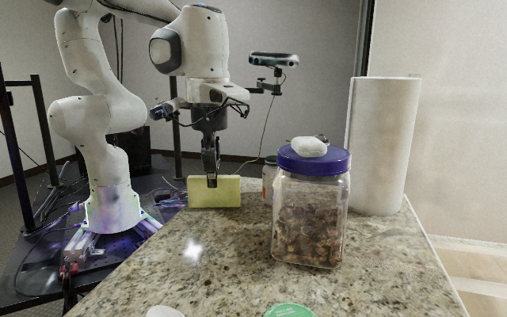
point-to-point distance the container near (x=303, y=202)–the white paper towel roll near (x=384, y=114): 0.27 metres
width of the container near (x=303, y=202) in scene: 0.11 metres
shallower of the container near (x=303, y=202) and the white paper towel roll: The container
